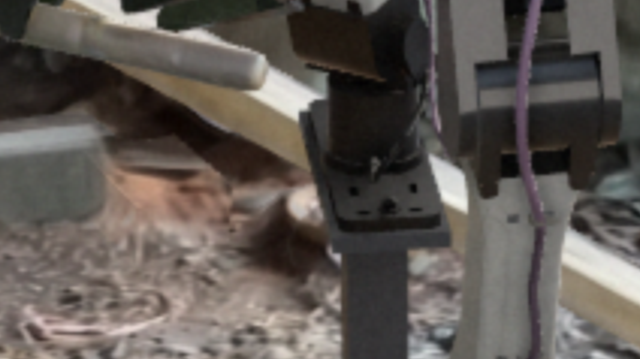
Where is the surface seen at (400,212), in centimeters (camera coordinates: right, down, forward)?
(5.3, 2.2, 389.1)

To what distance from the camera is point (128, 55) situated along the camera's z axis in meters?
3.465

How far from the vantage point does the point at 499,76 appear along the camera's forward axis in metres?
3.154

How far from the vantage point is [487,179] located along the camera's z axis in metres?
3.178

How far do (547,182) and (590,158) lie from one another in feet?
0.093

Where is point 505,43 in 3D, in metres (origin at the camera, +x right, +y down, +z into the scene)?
(0.100, -0.073, 3.151)

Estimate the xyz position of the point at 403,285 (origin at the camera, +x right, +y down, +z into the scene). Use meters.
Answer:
(0.057, 0.072, 3.995)

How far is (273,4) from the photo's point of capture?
3.493 meters

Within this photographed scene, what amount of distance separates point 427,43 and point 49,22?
0.487m

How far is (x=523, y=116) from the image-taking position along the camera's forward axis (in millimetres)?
3148

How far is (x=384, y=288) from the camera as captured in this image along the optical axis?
3.994 m

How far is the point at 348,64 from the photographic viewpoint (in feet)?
12.783

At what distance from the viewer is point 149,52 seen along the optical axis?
345.9 centimetres

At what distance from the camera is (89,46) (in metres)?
3.473
